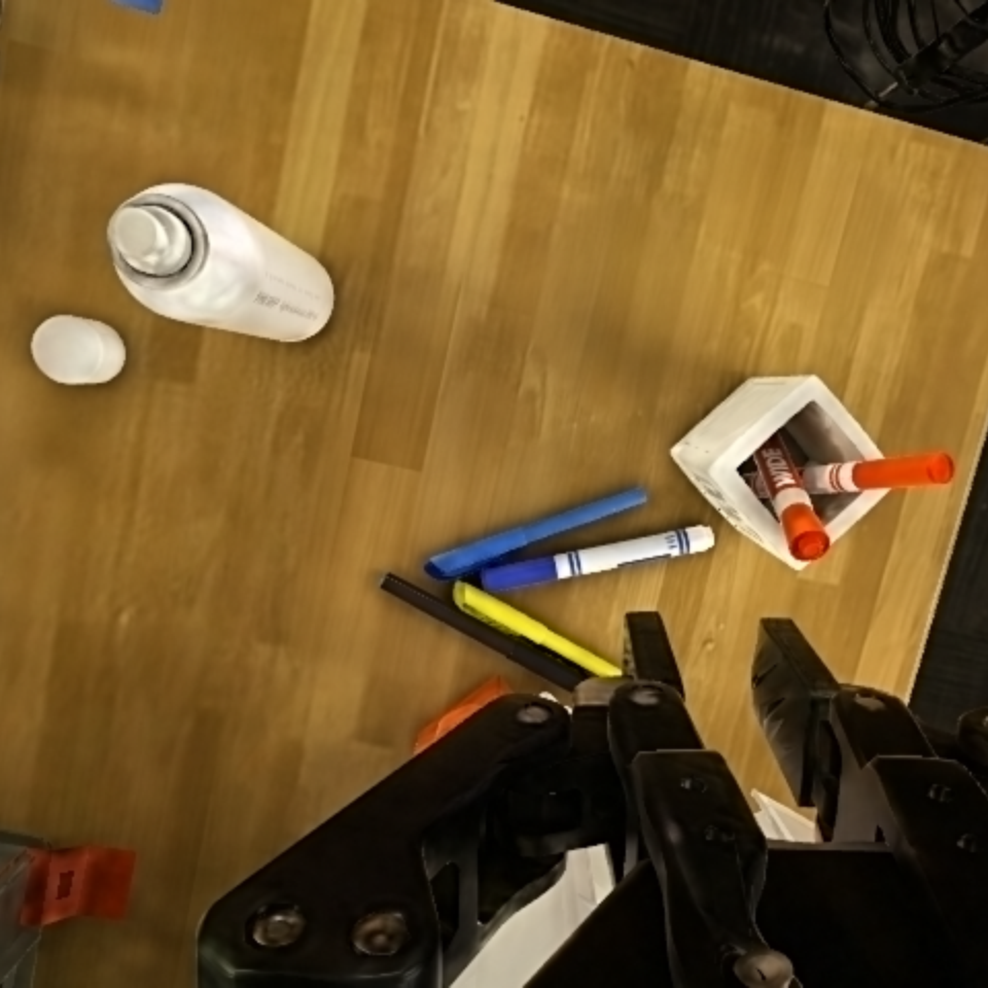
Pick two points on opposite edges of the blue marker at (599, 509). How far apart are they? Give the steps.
Actual span ≈ 7.4 cm
Edge pixels: (525, 535), (646, 493)
Span in the image = √((646 - 525)² + (535 - 493)²) = 128 px
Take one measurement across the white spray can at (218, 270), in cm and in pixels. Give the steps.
Actual span ≈ 4.7 cm
Edge pixels: (186, 322), (251, 218)
Span in the image = √((251 - 186)² + (322 - 218)²) = 123 px
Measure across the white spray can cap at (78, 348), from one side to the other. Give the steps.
Actual span ≈ 3.3 cm
Edge pixels: (78, 316), (78, 382)
Span in the image = 382 - 316 = 66 px
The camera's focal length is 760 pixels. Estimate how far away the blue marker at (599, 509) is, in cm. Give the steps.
Distance = focal length × actual span / span in the image = 760 × 7.4 / 128 = 43.9 cm
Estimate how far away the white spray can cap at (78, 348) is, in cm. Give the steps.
Distance = focal length × actual span / span in the image = 760 × 3.3 / 66 = 38.0 cm
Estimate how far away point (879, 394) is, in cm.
45.6
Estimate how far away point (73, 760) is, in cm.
44.2
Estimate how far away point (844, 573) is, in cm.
47.0
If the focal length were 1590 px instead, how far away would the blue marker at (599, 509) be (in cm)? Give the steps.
Distance = focal length × actual span / span in the image = 1590 × 7.4 / 128 = 91.9 cm
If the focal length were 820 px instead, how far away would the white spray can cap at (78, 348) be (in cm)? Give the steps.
Distance = focal length × actual span / span in the image = 820 × 3.3 / 66 = 41.0 cm
